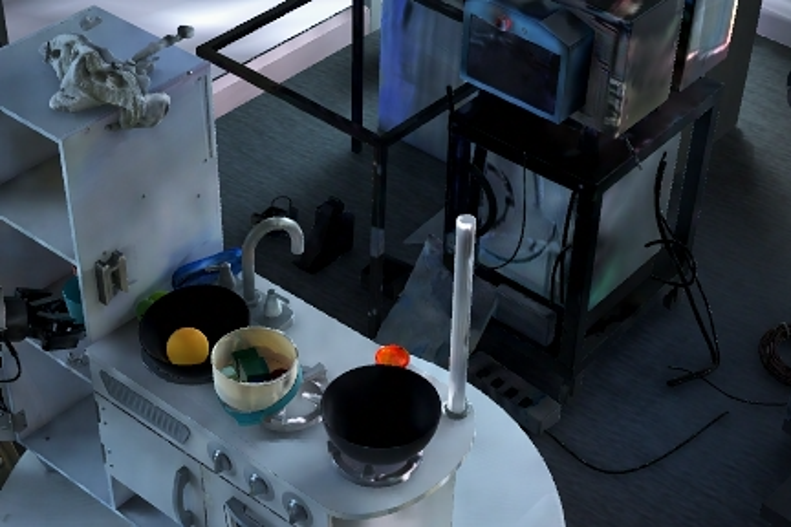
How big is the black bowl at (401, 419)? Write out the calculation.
Physical size ≈ 16.9 cm
Edge pixels: (320, 415), (441, 415)
Size in pixels = 441 - 320 = 121 px
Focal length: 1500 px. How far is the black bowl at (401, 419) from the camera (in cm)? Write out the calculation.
Distance = focal length × physical size / size in pixels = 1500 × 16.9 / 121 = 209.5 cm
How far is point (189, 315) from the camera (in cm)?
232.9
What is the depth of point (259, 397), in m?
2.131
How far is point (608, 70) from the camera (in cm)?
336.3
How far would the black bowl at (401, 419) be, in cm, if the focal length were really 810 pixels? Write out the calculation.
Distance = focal length × physical size / size in pixels = 810 × 16.9 / 121 = 113.1 cm
